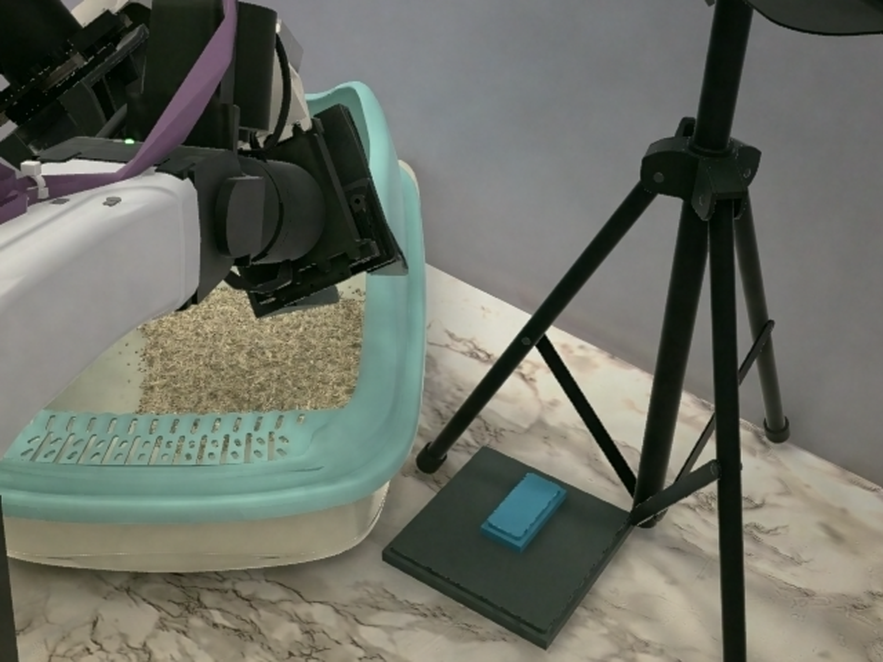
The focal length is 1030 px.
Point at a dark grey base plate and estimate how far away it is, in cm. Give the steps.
Position in the image: (551, 568)
Edges: (433, 496), (593, 584)
Apparent size = √((593 − 433)² + (584 − 496)²) = 183 px
Real size ≈ 12.8 cm
Depth = focal length × real size / apparent size = 1030 × 12.8 / 183 = 72.0 cm
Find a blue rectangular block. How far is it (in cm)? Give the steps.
Position in the image: (513, 516)
Edges: (506, 498), (542, 527)
Apparent size = √((542 − 506)² + (527 − 498)²) = 46 px
Real size ≈ 3.2 cm
Depth = focal length × real size / apparent size = 1030 × 3.2 / 46 = 71.7 cm
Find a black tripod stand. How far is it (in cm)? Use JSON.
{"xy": [720, 182], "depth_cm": 53.0}
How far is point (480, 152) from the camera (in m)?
0.918
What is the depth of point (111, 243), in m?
0.348
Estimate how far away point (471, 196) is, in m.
0.950
